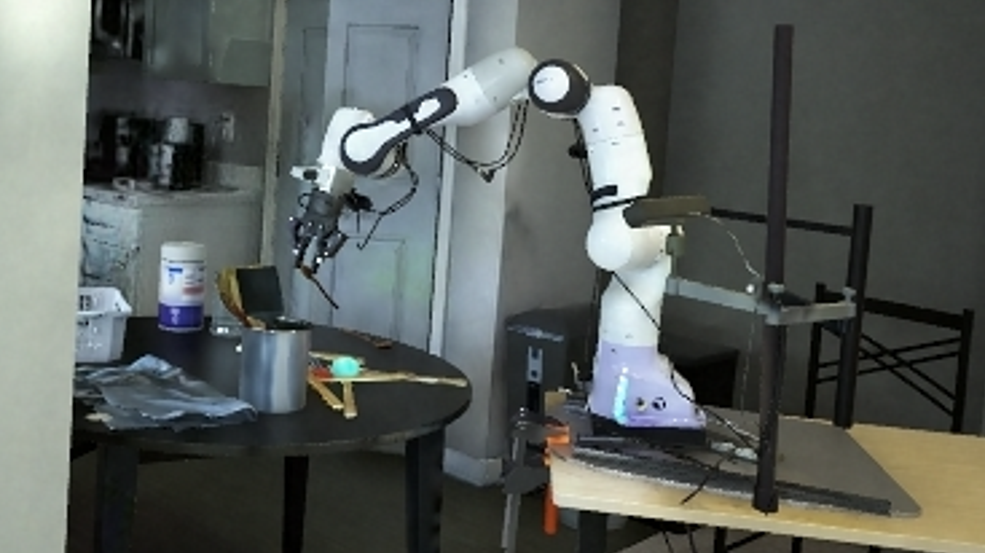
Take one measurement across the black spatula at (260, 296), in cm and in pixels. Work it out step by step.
Physical span ≈ 10.0 cm
Edge pixels: (256, 268), (264, 321)
Span in the image = sqrt((264 - 256)^2 + (321 - 268)^2) = 54 px
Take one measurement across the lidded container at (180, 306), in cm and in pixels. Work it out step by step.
Physical span ≈ 17.6 cm
Edge pixels: (179, 332), (183, 260)
Span in the image = sqrt((183 - 179)^2 + (332 - 260)^2) = 72 px
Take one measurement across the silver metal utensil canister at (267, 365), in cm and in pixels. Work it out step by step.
Physical span ≈ 12.7 cm
Edge pixels: (241, 365), (308, 365)
Span in the image = 308 - 241 = 67 px
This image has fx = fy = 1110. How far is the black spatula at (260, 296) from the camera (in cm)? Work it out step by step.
Distance = focal length * physical span / span in the image = 1110 * 10.0 / 54 = 205.6 cm
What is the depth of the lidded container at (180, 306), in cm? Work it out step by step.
Distance = focal length * physical span / span in the image = 1110 * 17.6 / 72 = 271.3 cm
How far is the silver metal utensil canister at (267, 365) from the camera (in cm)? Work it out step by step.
Distance = focal length * physical span / span in the image = 1110 * 12.7 / 67 = 210.4 cm
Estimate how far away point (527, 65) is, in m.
2.183
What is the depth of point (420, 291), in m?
4.096
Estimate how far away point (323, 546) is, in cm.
334.8
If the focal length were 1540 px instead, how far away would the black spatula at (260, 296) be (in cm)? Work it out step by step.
Distance = focal length * physical span / span in the image = 1540 * 10.0 / 54 = 285.2 cm
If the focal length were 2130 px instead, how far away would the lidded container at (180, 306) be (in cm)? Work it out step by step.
Distance = focal length * physical span / span in the image = 2130 * 17.6 / 72 = 520.7 cm
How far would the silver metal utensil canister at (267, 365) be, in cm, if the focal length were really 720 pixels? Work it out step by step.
Distance = focal length * physical span / span in the image = 720 * 12.7 / 67 = 136.5 cm
